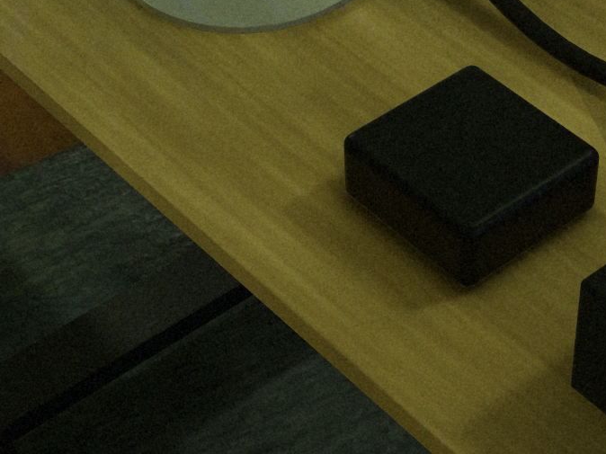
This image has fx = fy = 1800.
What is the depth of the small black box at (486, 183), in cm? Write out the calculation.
Real span ≈ 12.8 cm
Edge pixels: (392, 108), (551, 235)
Span in the image = √((551 - 392)² + (235 - 108)²) = 203 px
Depth = focal length · real span / span in the image = 1800 · 12.8 / 203 = 113.5 cm
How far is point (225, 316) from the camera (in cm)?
209.2
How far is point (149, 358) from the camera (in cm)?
204.8
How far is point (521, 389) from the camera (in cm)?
104.2
